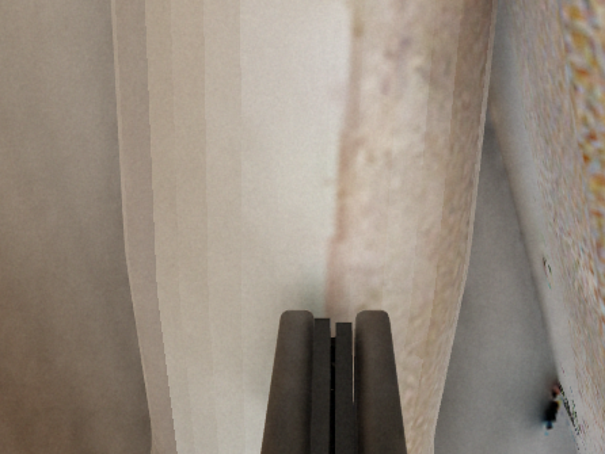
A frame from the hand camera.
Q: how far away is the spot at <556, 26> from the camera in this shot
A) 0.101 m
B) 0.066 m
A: A)
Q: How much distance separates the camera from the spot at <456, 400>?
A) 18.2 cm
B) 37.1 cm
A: A)
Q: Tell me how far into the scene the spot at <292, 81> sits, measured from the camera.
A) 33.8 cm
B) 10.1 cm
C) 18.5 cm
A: B)
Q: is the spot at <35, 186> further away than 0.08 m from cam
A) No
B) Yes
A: B)
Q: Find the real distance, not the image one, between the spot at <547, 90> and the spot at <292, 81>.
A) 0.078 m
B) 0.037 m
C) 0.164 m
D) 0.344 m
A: B)
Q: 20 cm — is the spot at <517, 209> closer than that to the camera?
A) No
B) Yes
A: B)
